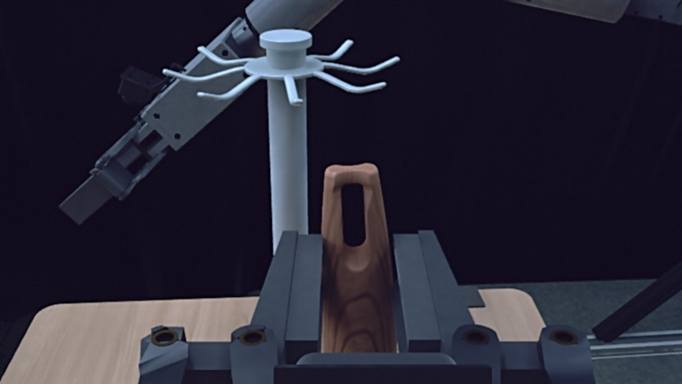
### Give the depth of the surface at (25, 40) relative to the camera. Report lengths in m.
1.551 meters

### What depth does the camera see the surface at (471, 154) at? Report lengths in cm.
181.9 centimeters

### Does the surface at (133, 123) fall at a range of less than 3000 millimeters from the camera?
yes

